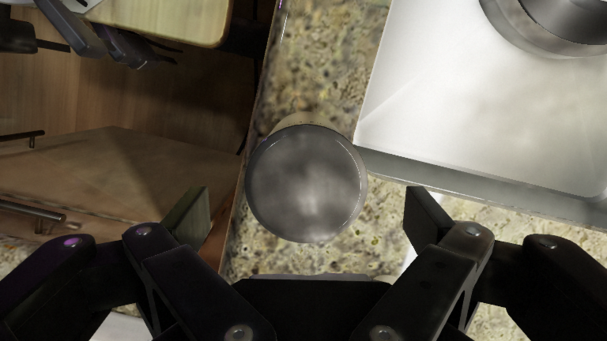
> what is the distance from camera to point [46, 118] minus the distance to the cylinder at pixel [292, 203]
38.0 inches
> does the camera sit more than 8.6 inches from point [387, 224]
Yes
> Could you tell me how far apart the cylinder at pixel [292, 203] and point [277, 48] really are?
6.4 inches
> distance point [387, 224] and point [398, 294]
10.1 inches
